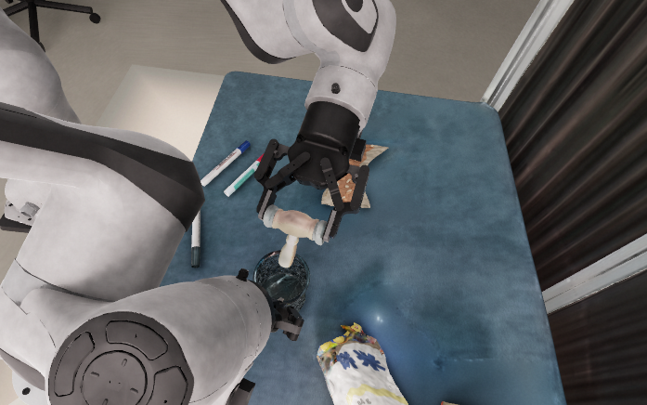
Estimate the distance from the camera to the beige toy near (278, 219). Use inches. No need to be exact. approximately 18 inches
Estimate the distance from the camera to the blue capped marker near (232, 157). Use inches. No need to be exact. approximately 31 inches
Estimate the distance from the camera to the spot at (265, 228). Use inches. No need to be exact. approximately 28 inches
